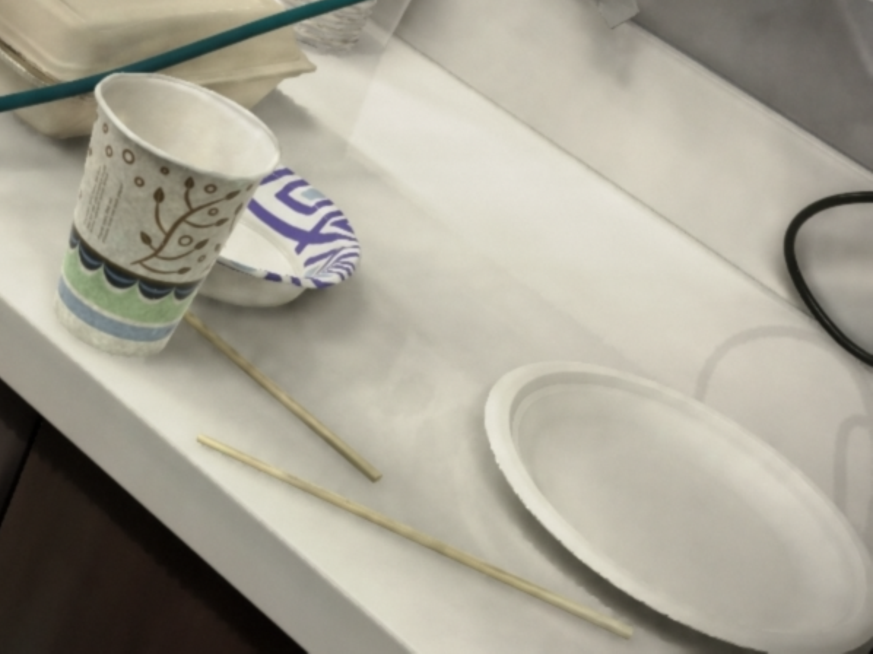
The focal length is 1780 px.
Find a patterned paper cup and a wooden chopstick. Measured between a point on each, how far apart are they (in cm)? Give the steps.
Patterned paper cup: at (158, 216), depth ≈ 80.5 cm
Wooden chopstick: at (403, 530), depth ≈ 81.9 cm
Difference across the image ≈ 18.2 cm
Depth difference = 81.9 - 80.5 = 1.4 cm
Straight-line distance = √(difference across the image² + depth difference²) = √(18.2² + 1.4²) = 18.3 cm
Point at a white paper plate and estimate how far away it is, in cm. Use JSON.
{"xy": [615, 504], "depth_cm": 91.9}
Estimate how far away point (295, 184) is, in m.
1.013
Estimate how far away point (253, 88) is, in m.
1.120
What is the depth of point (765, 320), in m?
1.213
